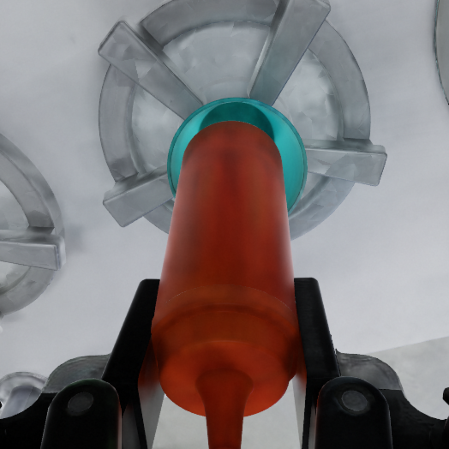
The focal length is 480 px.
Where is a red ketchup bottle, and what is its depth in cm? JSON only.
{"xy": [230, 197], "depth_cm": 12.6}
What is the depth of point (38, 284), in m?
0.28
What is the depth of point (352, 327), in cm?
32.1
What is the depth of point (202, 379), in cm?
9.8
